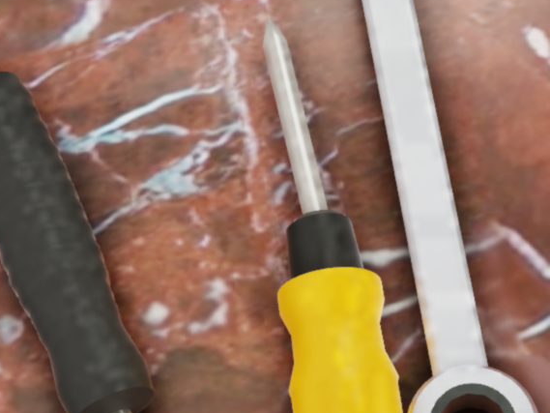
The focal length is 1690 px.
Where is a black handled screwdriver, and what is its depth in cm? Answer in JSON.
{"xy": [21, 195], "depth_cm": 32.9}
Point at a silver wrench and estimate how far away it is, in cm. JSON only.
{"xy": [511, 409], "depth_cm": 30.9}
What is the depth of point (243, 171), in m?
0.347
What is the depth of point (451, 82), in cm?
34.9
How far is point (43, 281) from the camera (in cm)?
32.2
